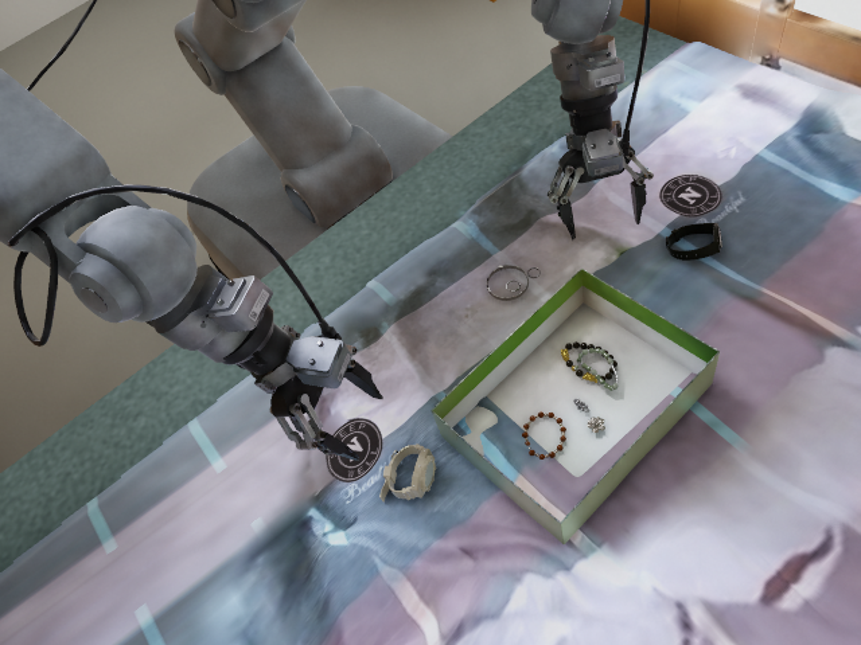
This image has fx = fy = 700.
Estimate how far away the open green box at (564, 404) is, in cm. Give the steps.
True size ≈ 28.5 cm
Endpoints: (493, 482), (651, 310)
Size in the image = sqrt((651 - 493)^2 + (482 - 310)^2) = 234 px
Depth = focal length * true size / size in the image = 700 * 28.5 / 234 = 85.3 cm
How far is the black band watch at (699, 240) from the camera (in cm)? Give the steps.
True size ≈ 7.1 cm
Endpoints: (666, 245), (720, 238)
Size in the image = sqrt((720 - 666)^2 + (245 - 238)^2) = 54 px
Depth = focal length * true size / size in the image = 700 * 7.1 / 54 = 92.0 cm
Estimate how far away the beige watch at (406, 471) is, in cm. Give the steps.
True size ≈ 6.5 cm
Endpoints: (405, 446), (408, 499)
Size in the image = sqrt((408 - 405)^2 + (499 - 446)^2) = 53 px
Depth = focal length * true size / size in the image = 700 * 6.5 / 53 = 85.8 cm
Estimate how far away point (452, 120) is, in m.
1.985
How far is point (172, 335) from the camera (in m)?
0.608
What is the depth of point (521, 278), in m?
0.999
